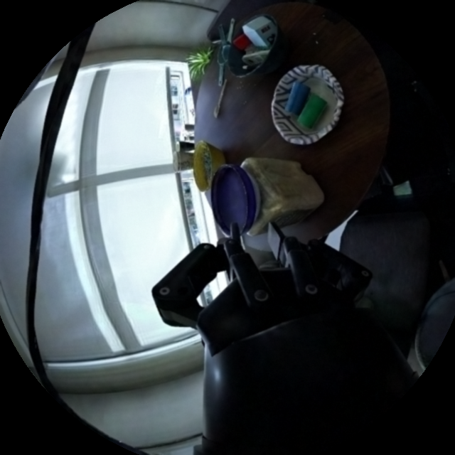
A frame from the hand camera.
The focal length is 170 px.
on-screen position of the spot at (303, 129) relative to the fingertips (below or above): above
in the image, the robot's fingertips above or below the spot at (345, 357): above
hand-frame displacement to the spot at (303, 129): right 11.6 cm, up 13.4 cm, forward 14.6 cm
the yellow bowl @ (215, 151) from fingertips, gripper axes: left 5.3 cm, up 8.6 cm, forward 37.7 cm
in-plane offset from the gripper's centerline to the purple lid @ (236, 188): left 1.2 cm, up 3.1 cm
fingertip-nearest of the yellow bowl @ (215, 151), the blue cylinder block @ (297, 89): the blue cylinder block
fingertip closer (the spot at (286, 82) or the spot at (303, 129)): the spot at (303, 129)
